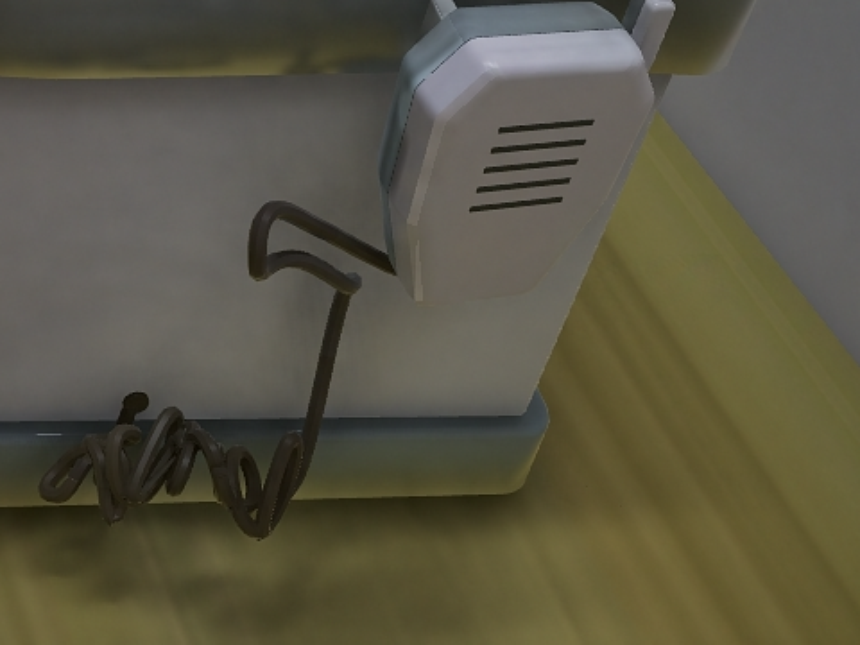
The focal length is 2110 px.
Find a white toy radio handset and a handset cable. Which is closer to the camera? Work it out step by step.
White toy radio handset: at (475, 165), depth ≈ 33.5 cm
Handset cable: at (117, 477), depth ≈ 38.3 cm
Compare the depths: 33.5 < 38.3
Closer to the camera: white toy radio handset
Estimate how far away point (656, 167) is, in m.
0.56
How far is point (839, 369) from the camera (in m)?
0.51
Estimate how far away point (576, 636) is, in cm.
42.3
